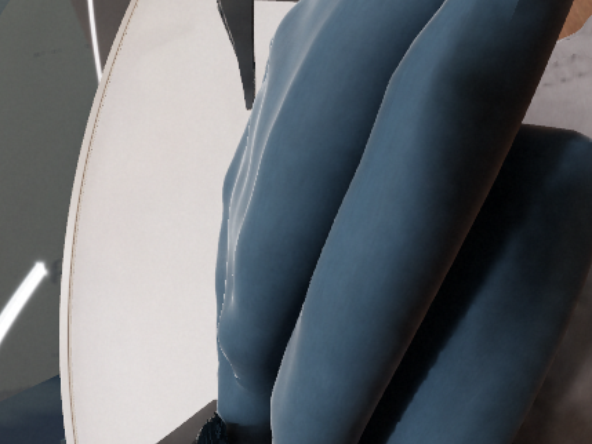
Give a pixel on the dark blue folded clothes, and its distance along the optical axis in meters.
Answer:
[351,368], 0.036 meters

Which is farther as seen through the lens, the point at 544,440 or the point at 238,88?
the point at 238,88

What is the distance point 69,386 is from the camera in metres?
0.38

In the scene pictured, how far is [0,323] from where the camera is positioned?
423mm

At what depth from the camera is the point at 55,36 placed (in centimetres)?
59.7

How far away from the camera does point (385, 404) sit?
0.190 ft

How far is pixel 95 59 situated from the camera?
584 mm

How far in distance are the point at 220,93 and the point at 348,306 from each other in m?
0.57

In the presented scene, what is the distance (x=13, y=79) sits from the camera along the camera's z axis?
55.6 cm

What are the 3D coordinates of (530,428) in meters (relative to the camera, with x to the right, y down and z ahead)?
(0.078, 0.068, 0.090)

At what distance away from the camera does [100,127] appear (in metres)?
0.51

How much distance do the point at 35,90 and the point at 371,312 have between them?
779 millimetres

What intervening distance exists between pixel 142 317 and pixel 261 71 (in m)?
0.42

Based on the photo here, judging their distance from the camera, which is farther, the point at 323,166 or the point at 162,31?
the point at 162,31

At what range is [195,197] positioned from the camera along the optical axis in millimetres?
488

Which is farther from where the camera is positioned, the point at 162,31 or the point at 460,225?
the point at 162,31

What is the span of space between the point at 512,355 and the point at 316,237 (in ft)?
0.09

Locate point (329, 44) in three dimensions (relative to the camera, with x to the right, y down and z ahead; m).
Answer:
(0.003, -0.017, 0.032)
